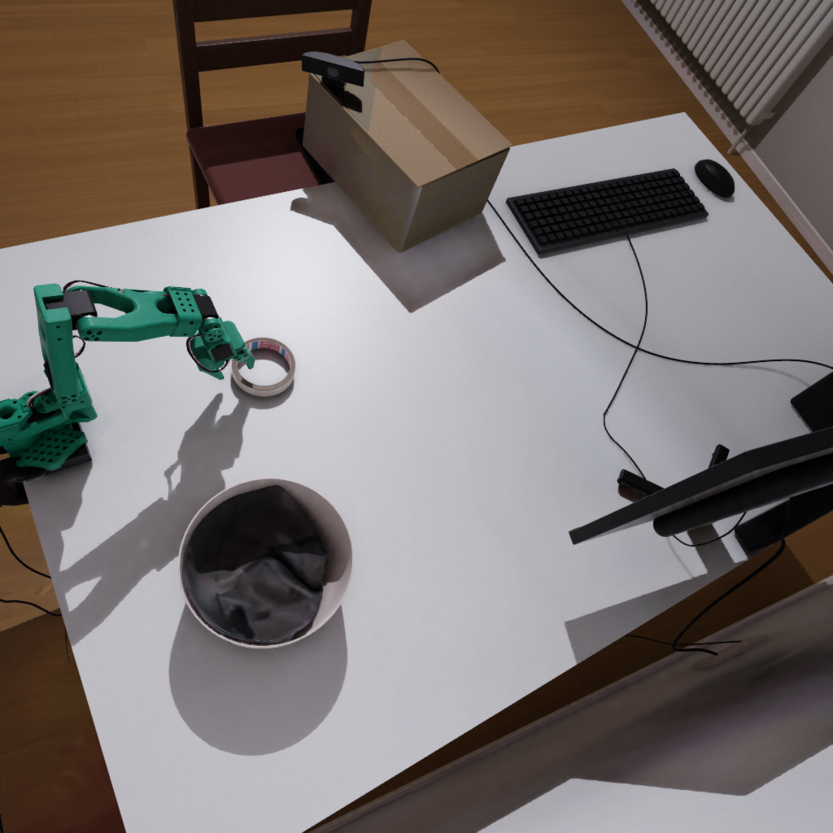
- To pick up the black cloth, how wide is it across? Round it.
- Approximately 0.2 metres.
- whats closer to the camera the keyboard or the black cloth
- The black cloth.
